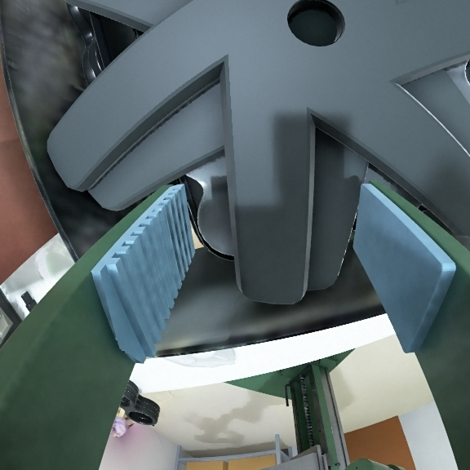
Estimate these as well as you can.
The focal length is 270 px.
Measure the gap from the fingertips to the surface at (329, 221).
49mm.
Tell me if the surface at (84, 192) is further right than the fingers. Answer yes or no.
No.
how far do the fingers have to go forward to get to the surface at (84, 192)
41mm.
